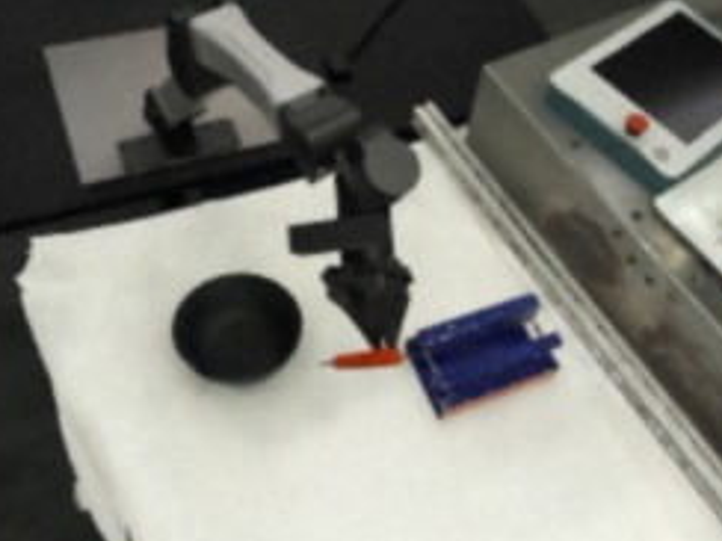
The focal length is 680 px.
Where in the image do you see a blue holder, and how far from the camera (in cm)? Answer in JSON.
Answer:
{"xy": [513, 359], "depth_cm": 89.9}

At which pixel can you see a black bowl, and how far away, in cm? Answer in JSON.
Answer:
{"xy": [217, 338], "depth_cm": 98.7}

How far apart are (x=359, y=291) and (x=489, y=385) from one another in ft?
1.00

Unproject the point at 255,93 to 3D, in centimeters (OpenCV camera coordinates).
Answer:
(-11.0, -19.0, 77.4)

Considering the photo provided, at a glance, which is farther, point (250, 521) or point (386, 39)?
point (386, 39)

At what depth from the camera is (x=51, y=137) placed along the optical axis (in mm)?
1256

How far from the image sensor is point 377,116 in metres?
1.33

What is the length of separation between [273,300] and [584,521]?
0.53 meters

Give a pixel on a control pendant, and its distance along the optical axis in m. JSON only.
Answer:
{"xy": [693, 99], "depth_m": 0.960}

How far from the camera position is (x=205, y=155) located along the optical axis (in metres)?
1.24

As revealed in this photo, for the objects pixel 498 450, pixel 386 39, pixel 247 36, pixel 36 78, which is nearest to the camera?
pixel 247 36

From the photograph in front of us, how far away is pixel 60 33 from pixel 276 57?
810mm

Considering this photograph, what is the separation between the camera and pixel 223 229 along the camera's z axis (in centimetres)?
109.3

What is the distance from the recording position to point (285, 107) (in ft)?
2.37

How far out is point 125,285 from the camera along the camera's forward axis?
3.257ft

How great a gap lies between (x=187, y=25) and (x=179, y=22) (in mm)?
12

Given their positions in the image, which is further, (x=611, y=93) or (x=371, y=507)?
(x=611, y=93)

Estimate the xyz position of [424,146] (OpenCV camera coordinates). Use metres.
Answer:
(0.118, -0.216, 1.218)

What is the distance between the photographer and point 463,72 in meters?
1.41

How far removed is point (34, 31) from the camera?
4.579 ft
